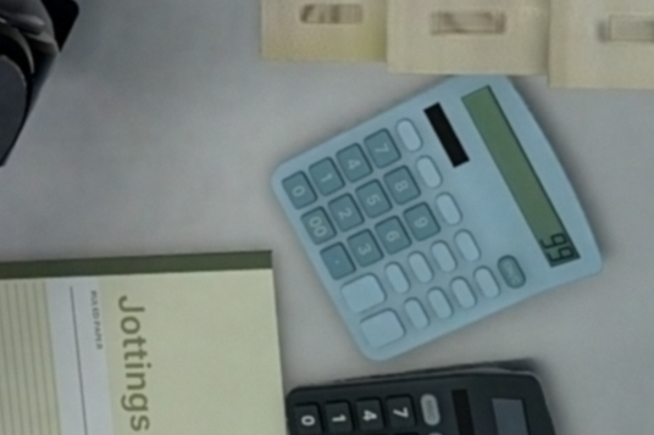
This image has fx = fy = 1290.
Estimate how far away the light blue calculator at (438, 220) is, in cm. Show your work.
Actual size ≈ 12.1 cm
Opposite edges: (383, 109), (487, 316)
Apparent size = sqrt((487 - 383)^2 + (316 - 109)^2) = 232 px
Distance = focal length * actual size / apparent size = 1290 * 12.1 / 232 = 67.3 cm
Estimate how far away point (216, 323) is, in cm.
71.9
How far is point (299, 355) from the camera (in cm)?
72.0
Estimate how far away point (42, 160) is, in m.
0.731
